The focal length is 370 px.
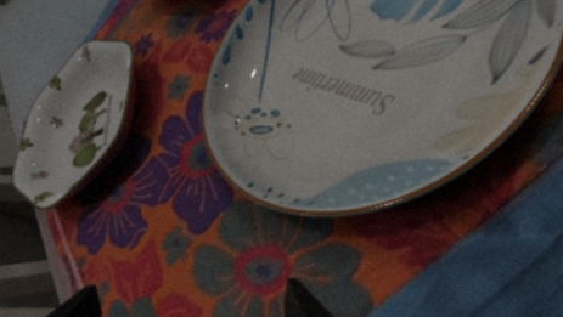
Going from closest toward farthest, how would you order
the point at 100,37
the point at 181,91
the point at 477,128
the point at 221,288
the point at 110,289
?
the point at 477,128 < the point at 221,288 < the point at 110,289 < the point at 181,91 < the point at 100,37

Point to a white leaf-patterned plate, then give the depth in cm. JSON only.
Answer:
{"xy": [371, 43], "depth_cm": 25.5}

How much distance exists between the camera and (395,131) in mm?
222

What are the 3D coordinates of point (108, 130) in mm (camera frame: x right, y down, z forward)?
(-182, -30, 363)

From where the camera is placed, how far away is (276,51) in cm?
29.0

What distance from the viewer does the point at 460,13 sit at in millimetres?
233

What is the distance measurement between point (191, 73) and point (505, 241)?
0.889 feet

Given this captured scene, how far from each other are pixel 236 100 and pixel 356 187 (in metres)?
0.119

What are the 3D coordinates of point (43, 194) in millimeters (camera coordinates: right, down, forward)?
(-240, 36, 333)

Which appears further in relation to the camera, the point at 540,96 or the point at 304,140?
the point at 304,140

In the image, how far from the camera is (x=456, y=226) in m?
0.194

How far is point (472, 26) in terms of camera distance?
226 mm

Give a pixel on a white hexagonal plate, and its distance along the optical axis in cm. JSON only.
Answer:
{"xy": [63, 152], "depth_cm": 39.1}

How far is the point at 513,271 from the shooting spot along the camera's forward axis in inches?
6.98

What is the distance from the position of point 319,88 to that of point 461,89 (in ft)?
0.272

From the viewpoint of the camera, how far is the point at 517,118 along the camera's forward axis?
6.76 inches

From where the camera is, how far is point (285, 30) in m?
0.292

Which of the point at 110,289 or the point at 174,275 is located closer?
the point at 174,275

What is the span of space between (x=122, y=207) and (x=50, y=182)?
0.117 meters
